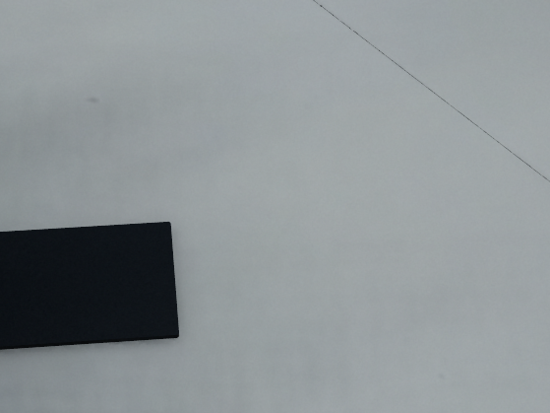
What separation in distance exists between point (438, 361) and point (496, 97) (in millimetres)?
145

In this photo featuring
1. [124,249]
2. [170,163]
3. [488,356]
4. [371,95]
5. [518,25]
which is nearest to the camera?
[488,356]

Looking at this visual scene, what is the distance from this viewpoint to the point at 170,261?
39.0 centimetres

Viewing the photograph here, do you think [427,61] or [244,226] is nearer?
[244,226]

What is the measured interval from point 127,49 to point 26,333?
0.16 meters

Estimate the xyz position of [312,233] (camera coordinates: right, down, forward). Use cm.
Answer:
(1.3, 1.0, 40.5)

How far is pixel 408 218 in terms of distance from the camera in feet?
1.35

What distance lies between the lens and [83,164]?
0.43m

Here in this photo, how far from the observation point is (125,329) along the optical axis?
0.37 metres

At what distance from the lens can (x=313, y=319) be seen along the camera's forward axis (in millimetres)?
375

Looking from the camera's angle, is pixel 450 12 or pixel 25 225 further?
pixel 450 12

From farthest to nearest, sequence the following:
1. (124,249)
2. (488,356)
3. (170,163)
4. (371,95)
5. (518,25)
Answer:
(518,25), (371,95), (170,163), (124,249), (488,356)

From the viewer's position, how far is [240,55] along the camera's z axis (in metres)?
0.48

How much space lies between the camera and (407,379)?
1.174 ft

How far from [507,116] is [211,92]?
0.394 feet

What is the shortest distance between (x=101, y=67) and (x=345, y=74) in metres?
0.10

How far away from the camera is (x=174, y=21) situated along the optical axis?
50.2 centimetres

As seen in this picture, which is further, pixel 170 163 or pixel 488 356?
pixel 170 163

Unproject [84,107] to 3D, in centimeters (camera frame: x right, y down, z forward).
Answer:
(-7.7, -4.0, 45.5)

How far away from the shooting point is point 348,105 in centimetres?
46.0

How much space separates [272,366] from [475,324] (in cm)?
7.0

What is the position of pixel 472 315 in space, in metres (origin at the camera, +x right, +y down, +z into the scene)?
(0.066, 0.037, 0.379)

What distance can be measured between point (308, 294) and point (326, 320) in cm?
1.3
